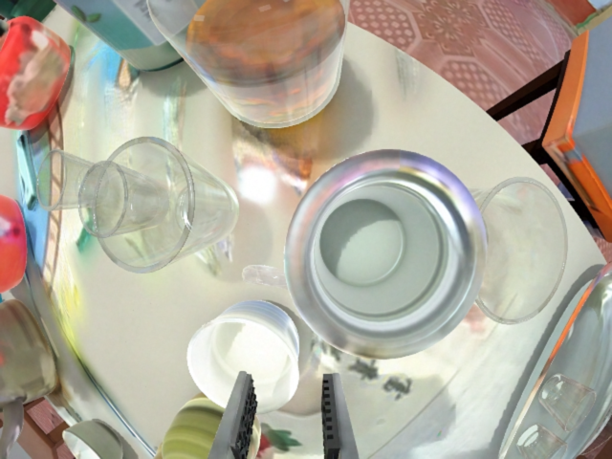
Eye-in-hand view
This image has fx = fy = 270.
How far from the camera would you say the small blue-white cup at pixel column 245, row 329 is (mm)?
Roughly 180 millimeters from the viewpoint.

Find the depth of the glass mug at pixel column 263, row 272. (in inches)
The depth is 4.4 inches.

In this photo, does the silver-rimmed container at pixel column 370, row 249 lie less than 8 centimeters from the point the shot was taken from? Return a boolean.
False

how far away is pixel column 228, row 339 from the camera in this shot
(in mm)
Around 174 millimeters.

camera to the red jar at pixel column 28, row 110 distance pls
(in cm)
15.8 centimeters or so.

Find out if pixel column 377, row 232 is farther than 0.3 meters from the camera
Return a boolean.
False

